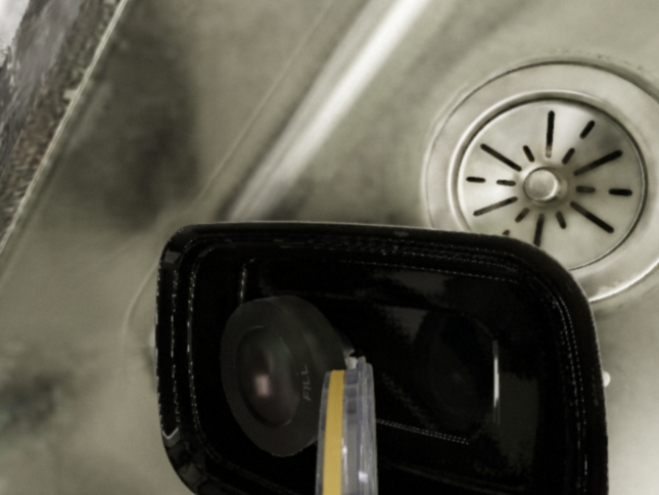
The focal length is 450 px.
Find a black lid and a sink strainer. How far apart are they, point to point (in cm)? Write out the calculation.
Black lid: pixel (263, 350), depth ≈ 24.7 cm
Sink strainer: pixel (561, 179), depth ≈ 23.1 cm
Offset across the image ≈ 18.1 cm
Depth offset = 24.7 - 23.1 = 1.6 cm
Straight-line distance = sqrt(offset across the image^2 + depth offset^2) = sqrt(18.1^2 + 1.6^2) = 18.2 cm
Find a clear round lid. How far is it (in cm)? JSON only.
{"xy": [335, 487], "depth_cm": 12.7}
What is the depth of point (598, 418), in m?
0.15
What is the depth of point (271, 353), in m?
0.24
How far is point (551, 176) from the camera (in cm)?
21.6
